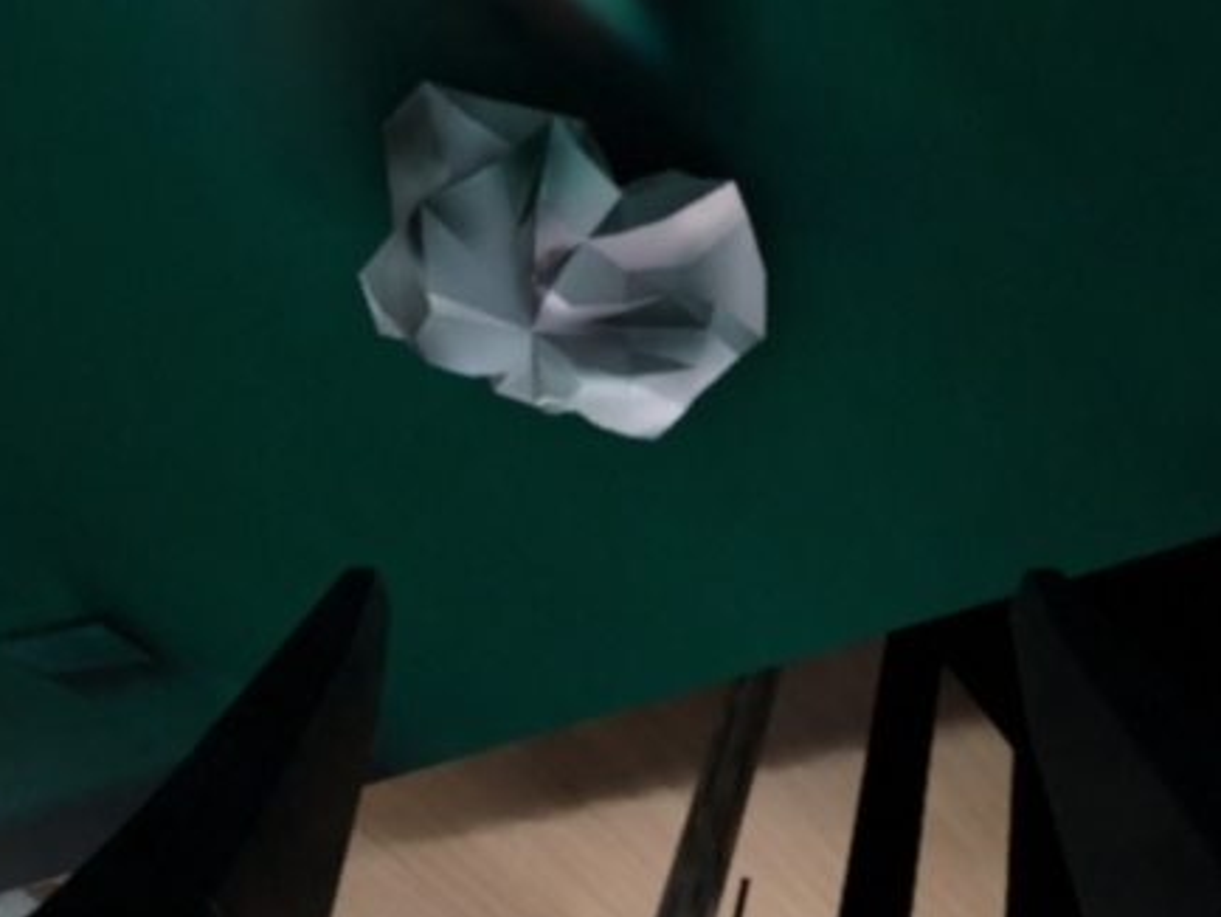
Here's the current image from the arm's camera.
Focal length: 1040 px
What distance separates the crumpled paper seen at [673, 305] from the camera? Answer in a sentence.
The camera sees the crumpled paper seen at [673, 305] at a depth of 20.4 centimeters.

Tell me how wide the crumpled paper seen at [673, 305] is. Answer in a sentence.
The estimated width of the crumpled paper seen at [673, 305] is 5.4 centimeters.

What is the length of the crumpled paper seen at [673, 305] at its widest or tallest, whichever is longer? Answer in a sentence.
Judging from the image, the crumpled paper seen at [673, 305] is about 8.2 centimeters long.

